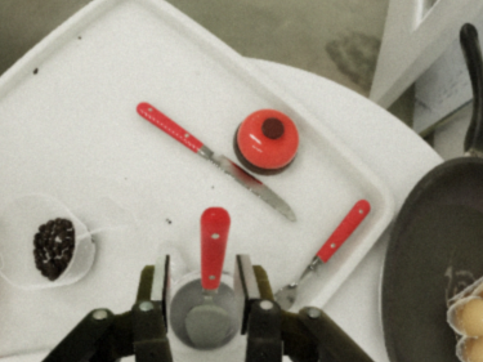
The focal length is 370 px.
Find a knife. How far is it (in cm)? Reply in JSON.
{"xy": [169, 126], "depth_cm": 37.8}
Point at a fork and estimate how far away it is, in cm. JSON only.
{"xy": [357, 214], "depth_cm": 36.3}
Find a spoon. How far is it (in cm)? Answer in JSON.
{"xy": [214, 235], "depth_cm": 21.4}
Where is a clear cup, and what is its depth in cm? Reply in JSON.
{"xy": [14, 254], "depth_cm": 32.3}
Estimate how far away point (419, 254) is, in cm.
36.6
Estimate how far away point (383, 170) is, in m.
0.39
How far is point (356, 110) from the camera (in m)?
0.40
